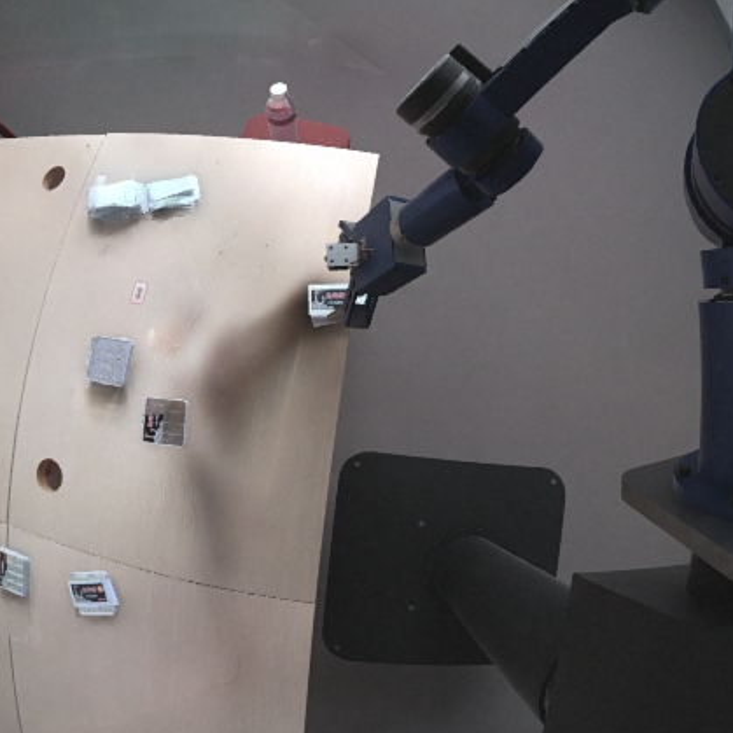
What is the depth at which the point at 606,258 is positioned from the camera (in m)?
1.537

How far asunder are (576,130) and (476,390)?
1.205 m

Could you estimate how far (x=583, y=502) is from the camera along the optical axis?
137.1 centimetres

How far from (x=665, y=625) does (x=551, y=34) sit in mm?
402

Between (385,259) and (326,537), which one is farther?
(326,537)

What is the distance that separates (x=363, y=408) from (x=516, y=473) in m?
0.539

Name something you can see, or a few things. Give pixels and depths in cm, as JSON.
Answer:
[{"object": "clear plastic hook box", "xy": [165, 432], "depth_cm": 62.0}]

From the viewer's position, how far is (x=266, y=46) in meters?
1.646

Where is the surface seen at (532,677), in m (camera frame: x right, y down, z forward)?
(0.166, 0.330, 0.396)

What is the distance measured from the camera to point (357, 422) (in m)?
1.388

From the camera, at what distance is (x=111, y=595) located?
0.569 metres

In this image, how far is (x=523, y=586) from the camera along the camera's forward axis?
56.6 cm

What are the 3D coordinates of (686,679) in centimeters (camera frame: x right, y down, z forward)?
(18.0, 18.7, 18.5)

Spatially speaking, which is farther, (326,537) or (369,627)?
(326,537)

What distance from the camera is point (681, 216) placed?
1.603 meters

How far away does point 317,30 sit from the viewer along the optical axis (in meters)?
1.676

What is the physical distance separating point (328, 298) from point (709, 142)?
1.779ft

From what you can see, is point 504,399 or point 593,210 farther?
point 593,210
